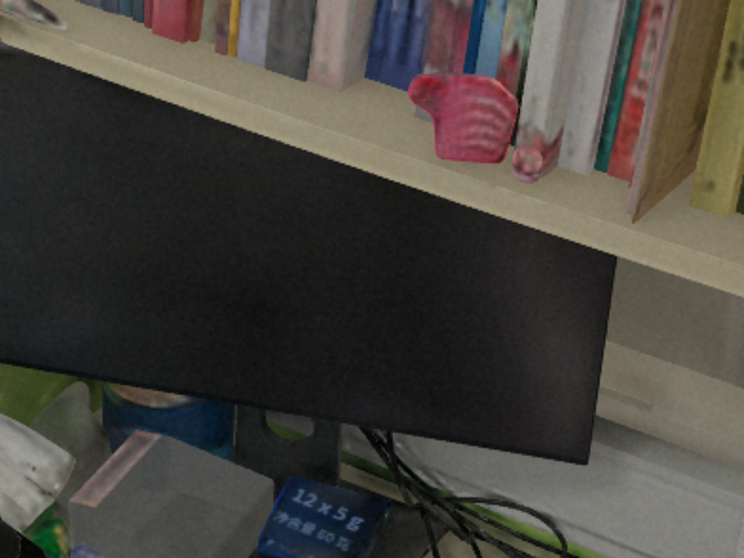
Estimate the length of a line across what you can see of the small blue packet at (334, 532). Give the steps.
Actual size ≈ 11.0 cm
Endpoints: (272, 508), (385, 553)
Size in the image = √((385 - 272)² + (553 - 508)²) = 122 px
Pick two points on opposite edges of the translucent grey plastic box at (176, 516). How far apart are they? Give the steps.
Actual size ≈ 16.1 cm
Endpoints: (89, 480), (254, 548)
Size in the image = √((254 - 89)² + (548 - 480)²) = 178 px
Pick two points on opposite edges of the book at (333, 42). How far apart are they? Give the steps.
Actual size ≈ 4.7 cm
Endpoints: (311, 40), (369, 47)
Size in the image = √((369 - 311)² + (47 - 40)²) = 58 px
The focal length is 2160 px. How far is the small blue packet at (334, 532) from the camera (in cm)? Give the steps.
Distance = focal length · actual size / size in the image = 2160 · 11.0 / 122 = 194.8 cm
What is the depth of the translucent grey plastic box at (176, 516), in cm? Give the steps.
Distance = focal length · actual size / size in the image = 2160 · 16.1 / 178 = 195.4 cm
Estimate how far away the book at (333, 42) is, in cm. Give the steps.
Distance = focal length · actual size / size in the image = 2160 · 4.7 / 58 = 175.0 cm
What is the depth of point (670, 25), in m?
1.43
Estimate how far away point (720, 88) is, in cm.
147.5
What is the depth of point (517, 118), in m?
1.59
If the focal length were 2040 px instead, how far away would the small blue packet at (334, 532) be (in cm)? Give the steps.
Distance = focal length · actual size / size in the image = 2040 · 11.0 / 122 = 183.9 cm
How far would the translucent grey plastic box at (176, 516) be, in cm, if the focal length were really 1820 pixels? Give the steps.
Distance = focal length · actual size / size in the image = 1820 · 16.1 / 178 = 164.6 cm
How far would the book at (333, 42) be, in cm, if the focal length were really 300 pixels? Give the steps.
Distance = focal length · actual size / size in the image = 300 · 4.7 / 58 = 24.3 cm
